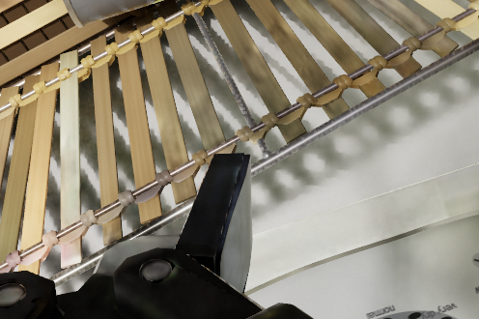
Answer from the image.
(1) Check whether the point at (36, 107) sits less than 200 millimeters away from the jaw tips.
Solution: nope
